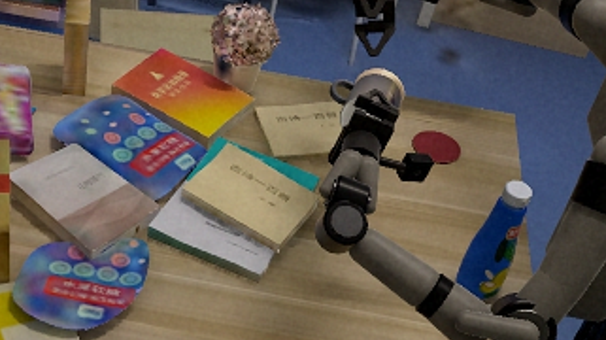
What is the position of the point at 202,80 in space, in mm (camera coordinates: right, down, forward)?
(-190, -170, 2030)

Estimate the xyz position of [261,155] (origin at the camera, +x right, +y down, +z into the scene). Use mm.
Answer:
(-74, -25, 1910)

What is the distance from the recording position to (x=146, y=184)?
179.9 centimetres

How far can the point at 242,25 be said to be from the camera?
6.450 feet

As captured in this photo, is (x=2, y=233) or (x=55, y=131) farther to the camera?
(x=55, y=131)

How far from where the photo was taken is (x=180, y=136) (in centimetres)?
190.1

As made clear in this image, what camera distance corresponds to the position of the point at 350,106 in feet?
5.71

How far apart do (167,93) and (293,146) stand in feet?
0.84

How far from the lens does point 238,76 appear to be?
79.48 inches

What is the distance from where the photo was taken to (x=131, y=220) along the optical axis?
1.72 metres

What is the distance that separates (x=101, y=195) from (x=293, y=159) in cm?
37.6

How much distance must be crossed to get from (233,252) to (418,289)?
0.36m

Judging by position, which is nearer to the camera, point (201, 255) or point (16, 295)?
point (16, 295)

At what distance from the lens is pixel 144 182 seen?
180.0cm

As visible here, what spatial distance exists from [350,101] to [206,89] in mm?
426

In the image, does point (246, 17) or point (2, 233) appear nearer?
point (2, 233)

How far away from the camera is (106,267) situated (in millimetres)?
1659
